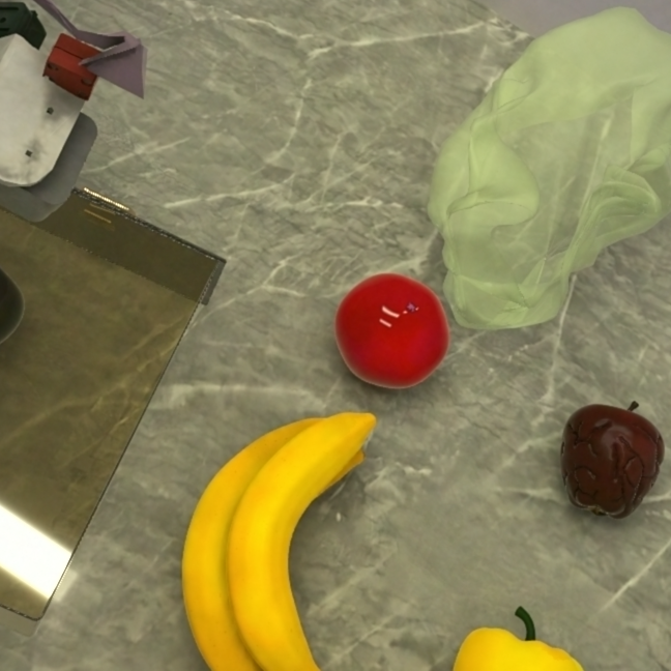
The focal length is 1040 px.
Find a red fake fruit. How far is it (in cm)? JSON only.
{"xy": [399, 347], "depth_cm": 62.3}
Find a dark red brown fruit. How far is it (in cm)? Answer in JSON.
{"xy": [619, 446], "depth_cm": 63.9}
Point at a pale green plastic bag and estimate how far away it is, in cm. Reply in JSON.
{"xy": [614, 168], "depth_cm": 60.3}
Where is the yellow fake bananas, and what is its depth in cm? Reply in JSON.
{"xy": [308, 458], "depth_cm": 55.7}
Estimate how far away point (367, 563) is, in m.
0.619
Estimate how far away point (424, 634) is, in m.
0.610
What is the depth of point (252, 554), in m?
0.525
